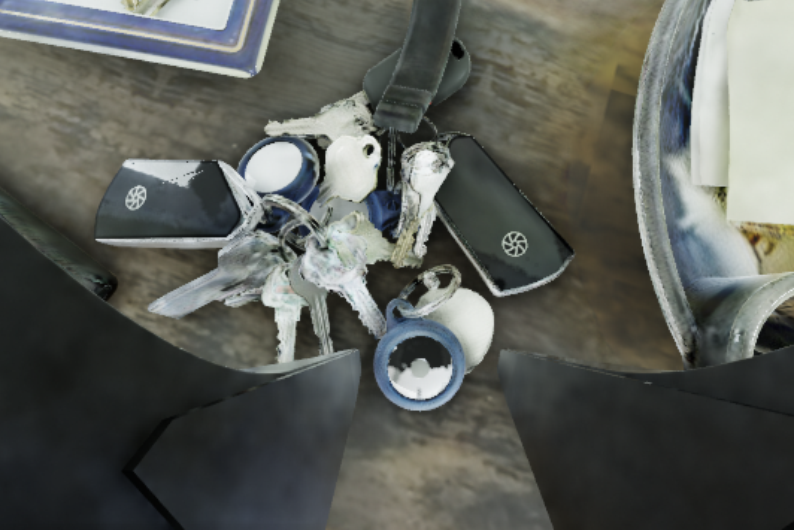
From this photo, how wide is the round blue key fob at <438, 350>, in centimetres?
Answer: 5.7 cm or so.
